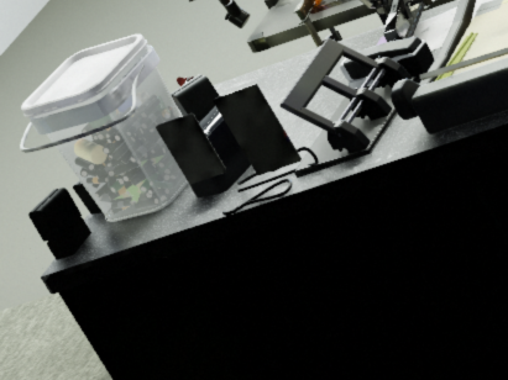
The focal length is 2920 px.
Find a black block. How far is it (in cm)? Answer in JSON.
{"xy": [56, 201], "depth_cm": 489.4}
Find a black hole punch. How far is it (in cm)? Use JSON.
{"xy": [372, 115], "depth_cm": 477.0}
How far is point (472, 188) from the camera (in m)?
4.588
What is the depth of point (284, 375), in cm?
485.5
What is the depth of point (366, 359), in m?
4.799
